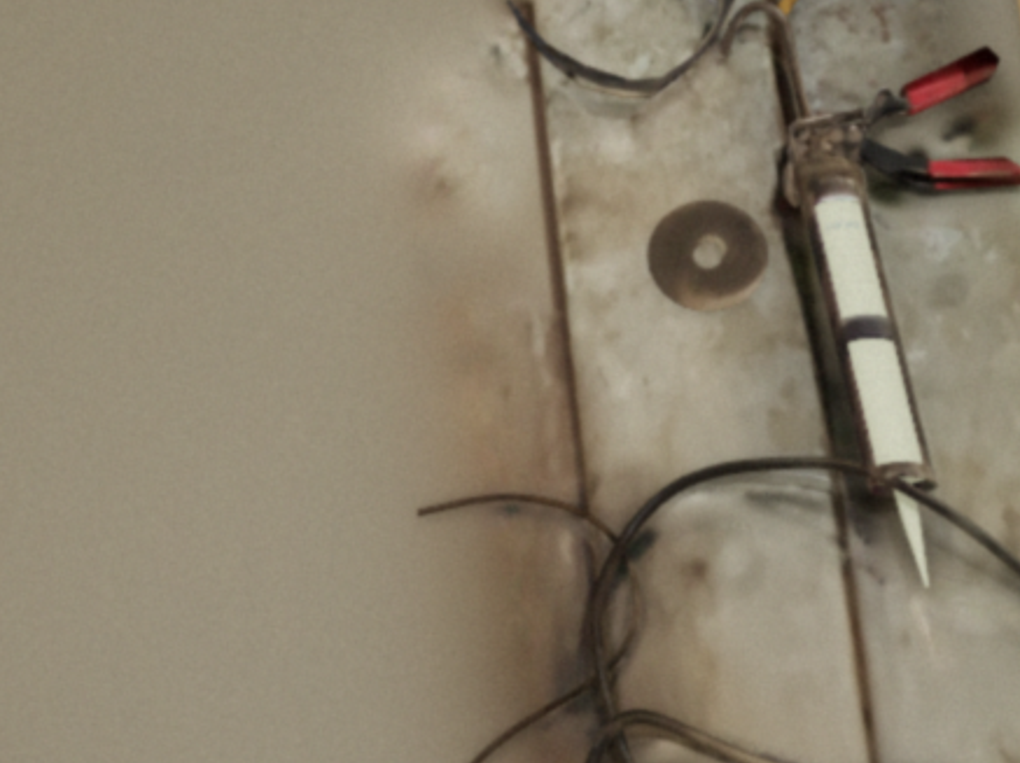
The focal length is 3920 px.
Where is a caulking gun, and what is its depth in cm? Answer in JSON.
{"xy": [867, 344], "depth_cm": 288.6}
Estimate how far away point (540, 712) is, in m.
2.83
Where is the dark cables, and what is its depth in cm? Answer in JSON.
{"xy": [647, 512], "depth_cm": 288.2}
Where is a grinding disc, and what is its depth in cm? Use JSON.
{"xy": [741, 234], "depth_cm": 298.1}
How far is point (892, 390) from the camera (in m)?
2.87
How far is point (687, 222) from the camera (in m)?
2.99
